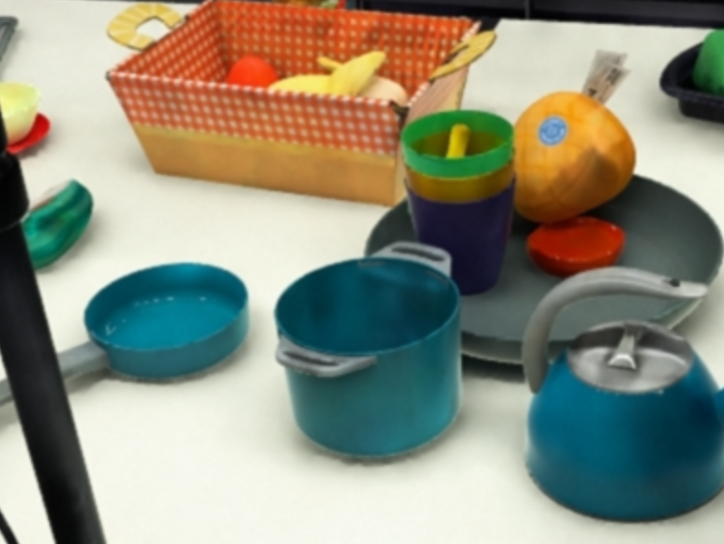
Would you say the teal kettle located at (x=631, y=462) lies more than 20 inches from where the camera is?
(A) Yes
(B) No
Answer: (A)
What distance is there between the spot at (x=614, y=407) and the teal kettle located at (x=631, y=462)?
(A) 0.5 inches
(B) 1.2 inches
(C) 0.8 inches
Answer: (B)
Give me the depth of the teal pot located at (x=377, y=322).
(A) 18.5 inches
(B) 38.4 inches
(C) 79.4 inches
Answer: (B)
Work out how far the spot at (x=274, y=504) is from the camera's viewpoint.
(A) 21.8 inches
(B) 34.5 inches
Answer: (B)
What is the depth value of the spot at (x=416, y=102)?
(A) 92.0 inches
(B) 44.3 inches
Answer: (B)
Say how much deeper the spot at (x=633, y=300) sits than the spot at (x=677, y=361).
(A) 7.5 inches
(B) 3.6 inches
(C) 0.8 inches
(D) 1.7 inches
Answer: (A)
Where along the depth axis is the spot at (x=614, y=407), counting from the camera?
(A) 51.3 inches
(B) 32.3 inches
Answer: (B)
